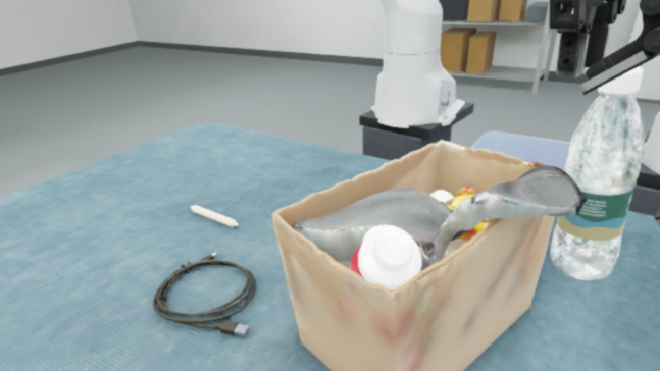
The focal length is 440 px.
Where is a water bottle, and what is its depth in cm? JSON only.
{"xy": [591, 153], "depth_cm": 42.7}
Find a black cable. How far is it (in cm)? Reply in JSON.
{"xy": [233, 327], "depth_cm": 44.9}
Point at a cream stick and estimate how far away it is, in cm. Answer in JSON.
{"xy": [210, 214], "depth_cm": 64.9}
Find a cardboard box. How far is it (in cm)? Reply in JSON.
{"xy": [361, 328], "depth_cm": 30.8}
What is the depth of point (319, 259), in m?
0.301
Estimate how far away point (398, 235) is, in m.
0.272
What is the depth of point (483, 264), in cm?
32.8
